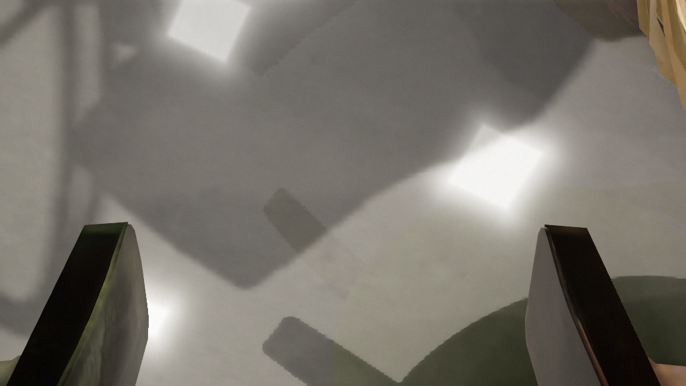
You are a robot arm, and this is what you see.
| the spot at column 118, row 358 depth estimate | 108 mm |
| the spot at column 3, row 369 depth estimate | 96 mm |
| the spot at column 626, row 357 depth estimate | 95 mm |
| the spot at column 595, row 254 depth estimate | 111 mm |
